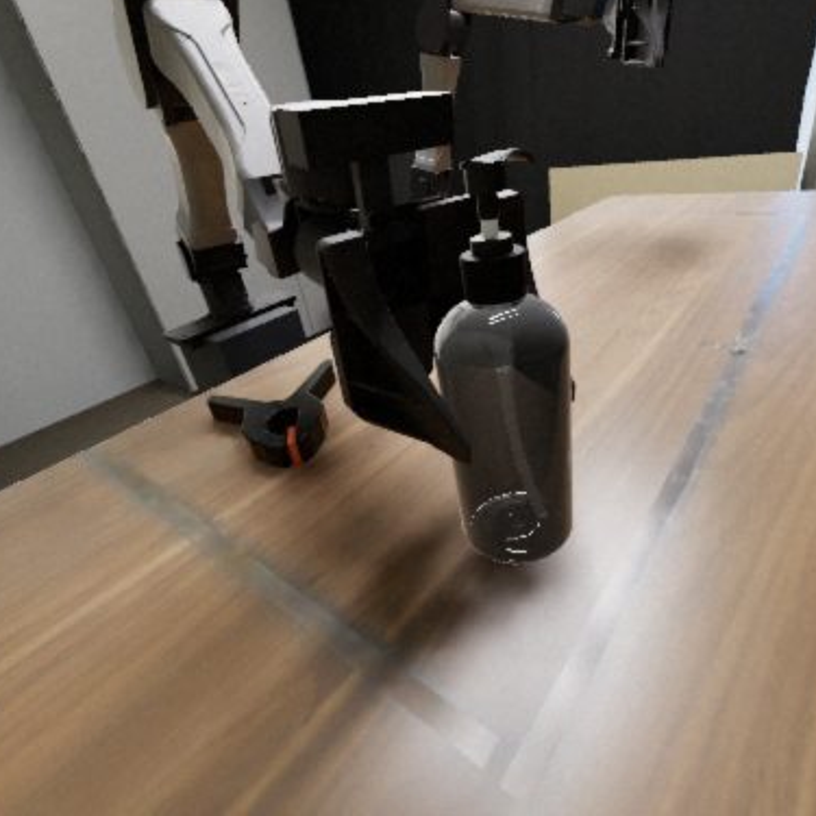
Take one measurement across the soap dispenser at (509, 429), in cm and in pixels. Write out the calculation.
Physical size ≈ 5.7 cm
Edge pixels: (461, 431), (571, 427)
Size in the image = √((571 - 461)² + (431 - 427)²) = 110 px
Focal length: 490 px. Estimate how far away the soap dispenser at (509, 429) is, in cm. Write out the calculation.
Depth = focal length · physical size / size in the image = 490 · 5.7 / 110 = 25.4 cm
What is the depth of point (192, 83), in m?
0.393
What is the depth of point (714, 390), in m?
0.412
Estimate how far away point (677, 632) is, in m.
0.234
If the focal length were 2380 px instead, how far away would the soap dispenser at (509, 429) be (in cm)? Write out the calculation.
Depth = focal length · physical size / size in the image = 2380 · 5.7 / 110 = 123.3 cm
